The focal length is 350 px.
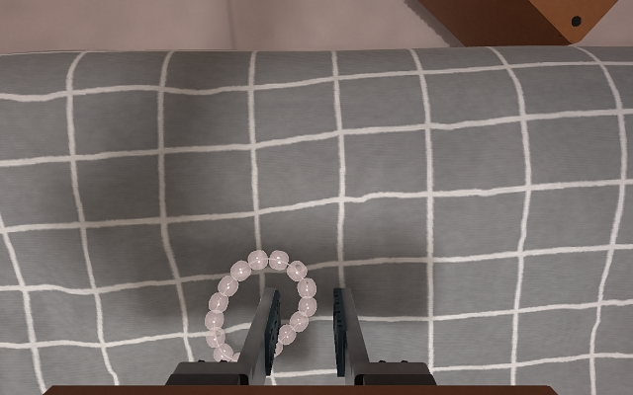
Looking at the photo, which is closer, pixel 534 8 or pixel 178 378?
pixel 178 378

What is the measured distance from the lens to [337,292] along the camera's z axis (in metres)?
0.188

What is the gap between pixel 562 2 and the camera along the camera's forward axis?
1.338ft

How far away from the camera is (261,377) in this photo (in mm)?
144

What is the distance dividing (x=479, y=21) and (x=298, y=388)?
1.889 feet

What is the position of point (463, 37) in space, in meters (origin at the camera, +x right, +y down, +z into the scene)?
(0.249, -0.272, 0.586)

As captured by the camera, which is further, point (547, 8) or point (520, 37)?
point (520, 37)

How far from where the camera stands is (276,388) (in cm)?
10.6

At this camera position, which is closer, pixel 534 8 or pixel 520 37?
pixel 534 8

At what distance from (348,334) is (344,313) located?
0.017 metres

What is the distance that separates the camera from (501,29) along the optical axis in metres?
0.491

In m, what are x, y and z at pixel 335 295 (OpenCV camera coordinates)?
(0.010, 0.052, 0.184)

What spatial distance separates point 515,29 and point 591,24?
8.4 centimetres

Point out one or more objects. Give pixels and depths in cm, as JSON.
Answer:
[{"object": "pale pink bead bracelet", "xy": [293, 272], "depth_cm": 19.1}]

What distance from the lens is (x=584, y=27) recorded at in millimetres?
414

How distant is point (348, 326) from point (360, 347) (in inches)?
0.60

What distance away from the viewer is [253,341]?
14.5 cm

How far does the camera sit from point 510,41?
1.645 ft
